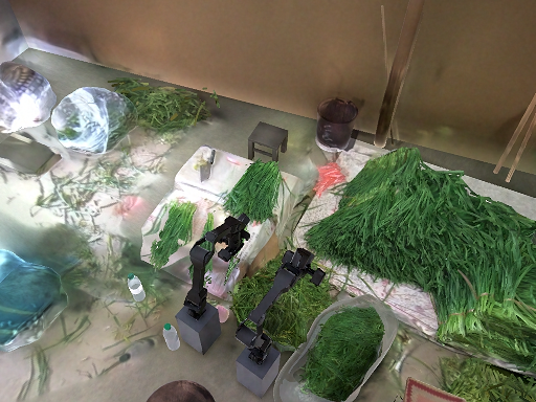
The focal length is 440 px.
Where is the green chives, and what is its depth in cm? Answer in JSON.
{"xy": [354, 341], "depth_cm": 213.0}
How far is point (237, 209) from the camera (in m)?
2.369
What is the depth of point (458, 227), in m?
2.313
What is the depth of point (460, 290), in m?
2.259
